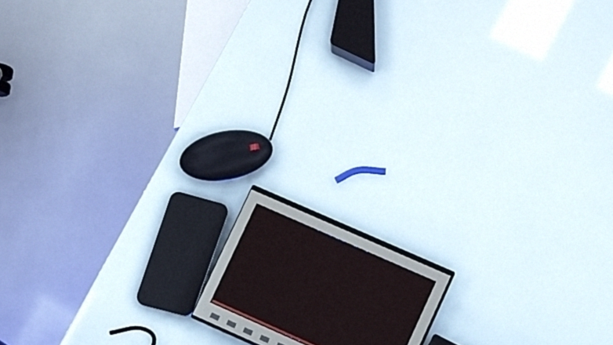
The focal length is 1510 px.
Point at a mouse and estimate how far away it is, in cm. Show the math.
Position in the image: (204, 157)
Edge pixels: (180, 165), (271, 145)
Span in the image = √((271 - 180)² + (165 - 145)²) = 93 px
Real span ≈ 12.6 cm
Depth = focal length × real span / span in the image = 1510 × 12.6 / 93 = 204.6 cm
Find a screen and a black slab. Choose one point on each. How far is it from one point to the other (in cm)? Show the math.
Screen: at (313, 291), depth ≈ 197.9 cm
Black slab: at (171, 269), depth ≈ 202.7 cm
Gap across the image ≈ 18.9 cm
Depth gap = 202.7 - 197.9 = 4.8 cm
Distance = √(gap across the image² + depth gap²) = √(18.9² + 4.8²) = 19.5 cm
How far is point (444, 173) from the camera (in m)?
2.03
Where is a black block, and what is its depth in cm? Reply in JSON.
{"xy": [357, 16], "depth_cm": 203.5}
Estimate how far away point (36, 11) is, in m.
2.86
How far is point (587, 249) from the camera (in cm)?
200.0
